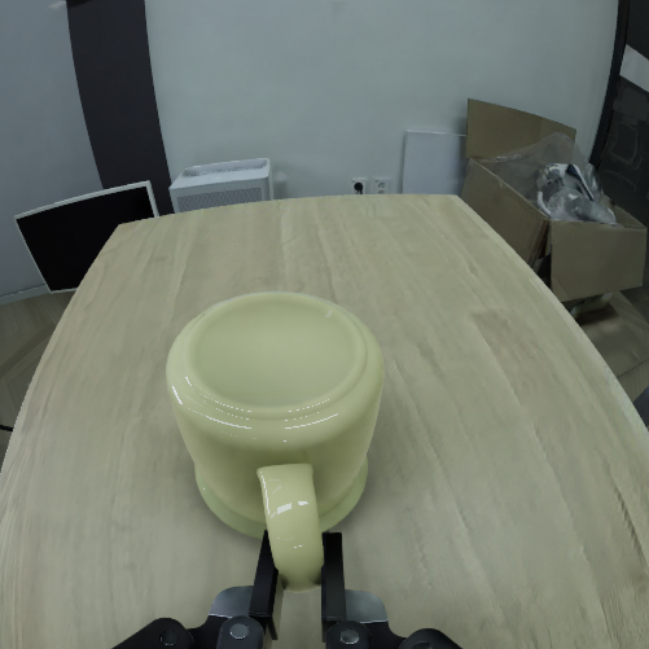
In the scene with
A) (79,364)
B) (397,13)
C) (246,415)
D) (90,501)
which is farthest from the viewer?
(397,13)

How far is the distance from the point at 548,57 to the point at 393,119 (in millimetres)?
943

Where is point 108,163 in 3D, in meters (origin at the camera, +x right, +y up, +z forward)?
(-0.917, 0.683, 1.100)

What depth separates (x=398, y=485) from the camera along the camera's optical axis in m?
0.170

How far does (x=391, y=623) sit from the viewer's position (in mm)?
114

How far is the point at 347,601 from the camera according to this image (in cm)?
7.5

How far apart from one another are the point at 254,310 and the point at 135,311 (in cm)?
19.7

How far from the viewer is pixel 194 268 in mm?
319

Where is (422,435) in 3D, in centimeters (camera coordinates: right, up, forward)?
(6.1, -6.8, 19.2)

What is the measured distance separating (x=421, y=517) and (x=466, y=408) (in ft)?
0.265

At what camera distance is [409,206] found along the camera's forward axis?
422mm

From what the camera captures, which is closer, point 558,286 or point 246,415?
point 246,415

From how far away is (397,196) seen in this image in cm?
44.7

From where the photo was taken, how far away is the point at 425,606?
0.119m

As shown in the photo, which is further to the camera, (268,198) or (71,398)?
(268,198)

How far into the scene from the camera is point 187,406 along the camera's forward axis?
0.322 feet

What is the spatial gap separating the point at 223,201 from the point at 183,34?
0.717 m

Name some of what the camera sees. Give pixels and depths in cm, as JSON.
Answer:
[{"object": "yellow cup", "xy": [272, 447], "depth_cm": 9.3}]
